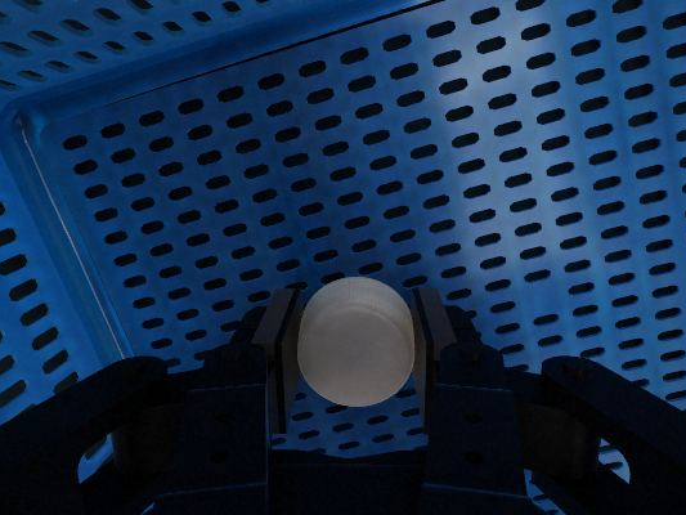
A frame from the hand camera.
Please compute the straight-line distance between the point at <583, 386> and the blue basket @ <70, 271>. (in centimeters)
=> approximately 14.7 centimetres
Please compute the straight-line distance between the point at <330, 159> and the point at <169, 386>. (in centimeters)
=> approximately 8.1 centimetres
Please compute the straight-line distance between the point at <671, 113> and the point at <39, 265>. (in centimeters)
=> approximately 18.3 centimetres
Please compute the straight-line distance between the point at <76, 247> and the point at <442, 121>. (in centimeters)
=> approximately 11.6 centimetres
